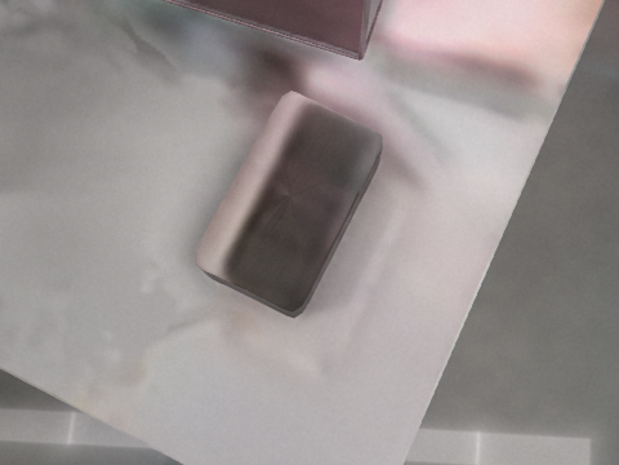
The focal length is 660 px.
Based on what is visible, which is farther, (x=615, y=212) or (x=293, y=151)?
(x=615, y=212)

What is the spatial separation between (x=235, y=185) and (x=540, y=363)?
2.928 ft

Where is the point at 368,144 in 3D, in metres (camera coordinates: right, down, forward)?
(0.032, -0.049, 0.363)

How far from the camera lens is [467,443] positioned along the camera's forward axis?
1.080 metres

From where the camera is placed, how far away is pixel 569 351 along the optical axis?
3.625 ft

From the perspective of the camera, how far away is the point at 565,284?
112.8 cm

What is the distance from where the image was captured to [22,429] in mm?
1106

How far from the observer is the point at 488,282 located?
1.133m

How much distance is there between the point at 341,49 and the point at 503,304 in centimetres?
81.1

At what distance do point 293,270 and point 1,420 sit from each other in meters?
0.959

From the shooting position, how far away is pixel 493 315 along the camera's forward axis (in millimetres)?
1121

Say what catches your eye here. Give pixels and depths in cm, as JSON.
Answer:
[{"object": "small rectangular block", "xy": [276, 247], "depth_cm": 35.3}]

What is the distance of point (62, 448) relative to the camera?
1.098 metres

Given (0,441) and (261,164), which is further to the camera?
(0,441)

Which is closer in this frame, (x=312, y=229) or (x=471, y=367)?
(x=312, y=229)

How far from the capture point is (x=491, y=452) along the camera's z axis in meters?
1.076

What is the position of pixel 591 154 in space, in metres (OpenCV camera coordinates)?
(0.508, -0.141, 1.175)

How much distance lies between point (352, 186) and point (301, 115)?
50 mm
